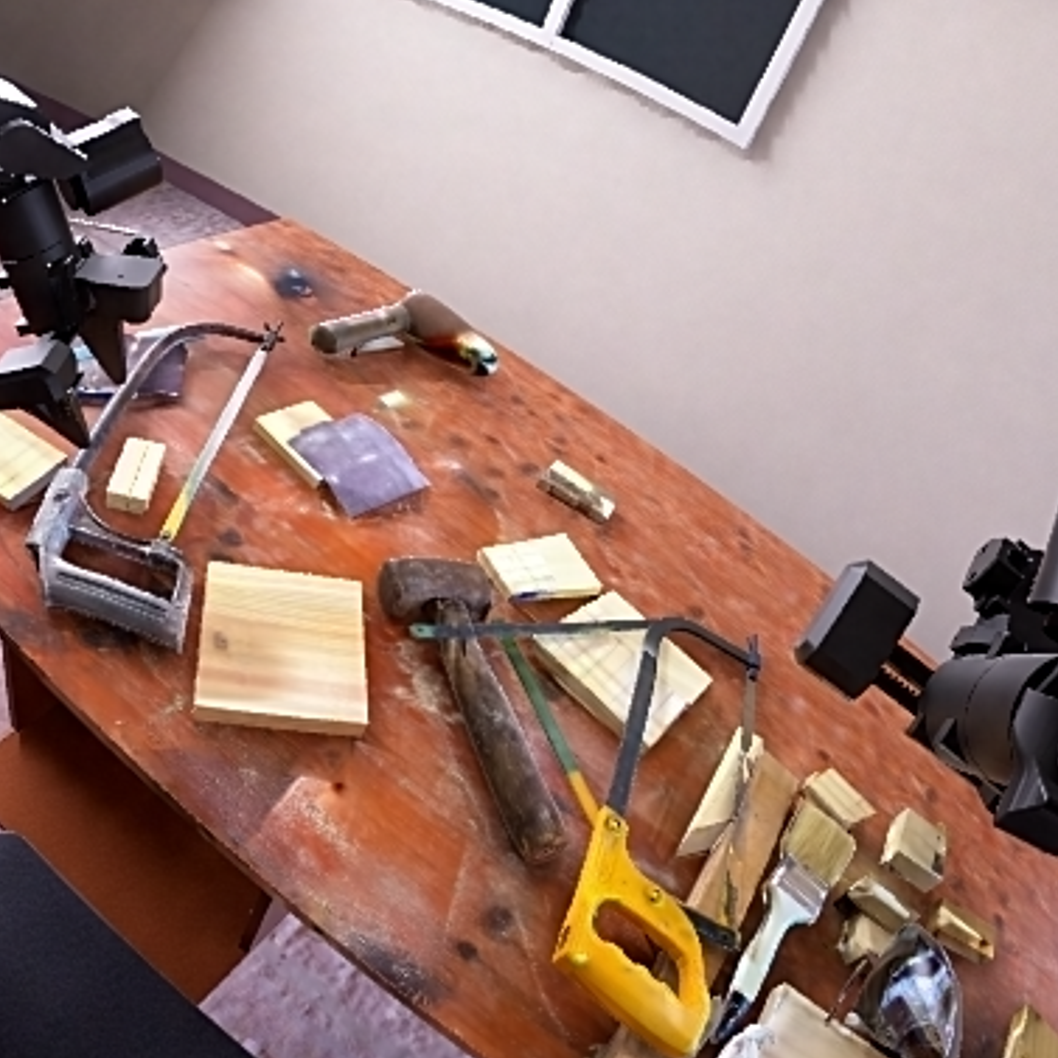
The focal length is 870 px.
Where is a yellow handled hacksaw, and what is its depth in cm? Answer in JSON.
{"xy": [599, 879], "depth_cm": 54.0}
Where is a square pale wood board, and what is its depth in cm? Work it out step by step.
Pixel: (262, 646)
Edges: (199, 640), (364, 657)
Size in pixels = √((364 - 199)² + (657 - 640)²) = 166 px
Physical size ≈ 12.2 cm
Depth = focal length × physical size / size in pixels = 870 × 12.2 / 166 = 63.9 cm
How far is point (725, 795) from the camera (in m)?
0.66
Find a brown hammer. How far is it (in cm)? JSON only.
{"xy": [405, 590], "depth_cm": 67.3}
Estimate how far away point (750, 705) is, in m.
0.75
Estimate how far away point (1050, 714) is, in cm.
25.7
